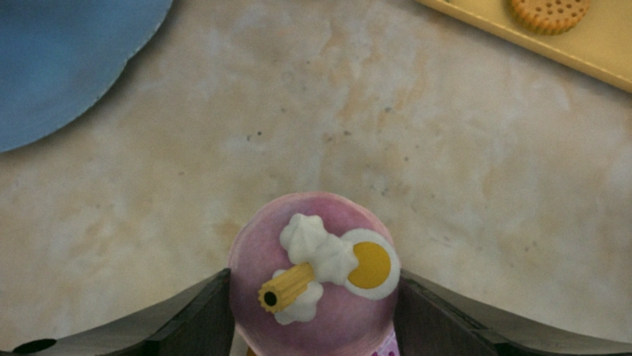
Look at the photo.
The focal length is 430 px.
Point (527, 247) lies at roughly 23.3 cm from the camera.
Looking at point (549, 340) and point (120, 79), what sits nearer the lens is point (549, 340).
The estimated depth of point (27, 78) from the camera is 26.3 cm.
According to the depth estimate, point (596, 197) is 24.1 cm from the camera.
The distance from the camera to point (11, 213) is 24.0 cm.
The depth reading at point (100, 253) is 23.3 cm.
